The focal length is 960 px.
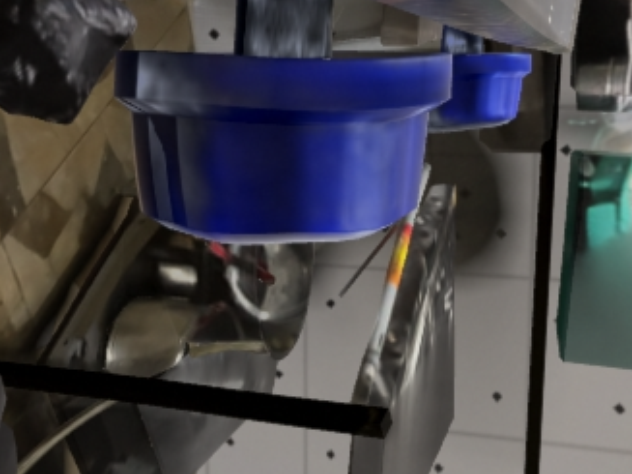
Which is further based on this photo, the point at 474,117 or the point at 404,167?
the point at 474,117

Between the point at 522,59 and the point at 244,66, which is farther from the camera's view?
the point at 522,59

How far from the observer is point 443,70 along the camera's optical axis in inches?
4.89

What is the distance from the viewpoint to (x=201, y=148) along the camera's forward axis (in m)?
0.11

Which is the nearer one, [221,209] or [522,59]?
[221,209]

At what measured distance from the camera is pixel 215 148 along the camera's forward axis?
0.11 meters

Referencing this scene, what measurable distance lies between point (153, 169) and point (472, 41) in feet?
0.87

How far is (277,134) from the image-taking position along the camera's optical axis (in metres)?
0.12

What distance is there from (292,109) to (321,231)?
0.02m

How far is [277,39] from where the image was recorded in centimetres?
12.4

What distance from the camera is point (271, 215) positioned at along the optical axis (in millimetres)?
117

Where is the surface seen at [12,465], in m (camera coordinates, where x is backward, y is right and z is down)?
(-0.097, -0.031, 0.024)

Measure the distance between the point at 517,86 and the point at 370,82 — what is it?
0.27 meters

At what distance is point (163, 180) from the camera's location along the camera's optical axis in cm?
12.1

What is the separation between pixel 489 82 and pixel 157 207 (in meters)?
0.26

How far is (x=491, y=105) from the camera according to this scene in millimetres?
361

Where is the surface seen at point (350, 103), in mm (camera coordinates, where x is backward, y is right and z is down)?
(-113, 4, -16)

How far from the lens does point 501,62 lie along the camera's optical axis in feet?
1.17

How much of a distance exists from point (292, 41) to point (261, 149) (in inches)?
0.70

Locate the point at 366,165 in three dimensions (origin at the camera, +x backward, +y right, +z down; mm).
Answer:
(-119, 6, -9)
